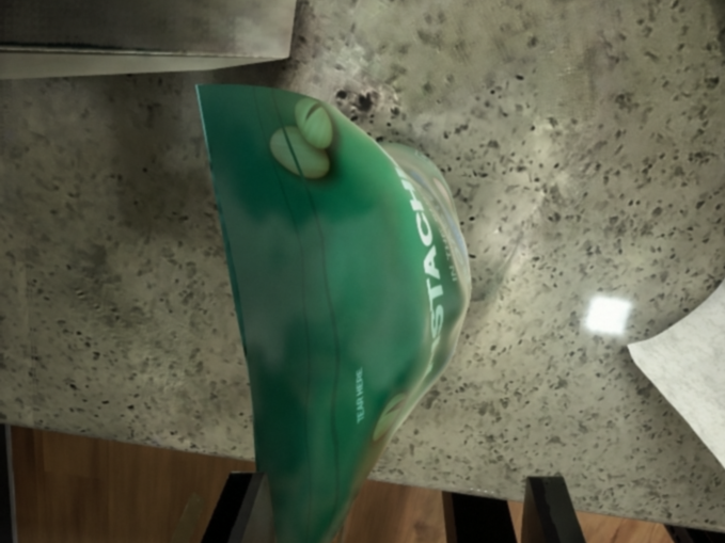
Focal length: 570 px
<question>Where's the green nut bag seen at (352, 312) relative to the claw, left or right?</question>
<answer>left</answer>
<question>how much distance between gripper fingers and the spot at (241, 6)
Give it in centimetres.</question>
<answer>~13.0 cm</answer>
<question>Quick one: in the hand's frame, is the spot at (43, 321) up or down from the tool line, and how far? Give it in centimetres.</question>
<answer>down 3.7 cm</answer>
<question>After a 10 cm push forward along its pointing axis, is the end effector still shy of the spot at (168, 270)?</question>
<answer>yes</answer>
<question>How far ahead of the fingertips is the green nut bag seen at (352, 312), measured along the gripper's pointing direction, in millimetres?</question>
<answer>~26 mm</answer>
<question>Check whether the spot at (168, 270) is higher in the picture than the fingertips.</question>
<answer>yes</answer>
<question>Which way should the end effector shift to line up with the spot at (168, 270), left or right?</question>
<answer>left</answer>
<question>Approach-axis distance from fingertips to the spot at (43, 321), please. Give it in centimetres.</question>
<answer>~17.1 cm</answer>
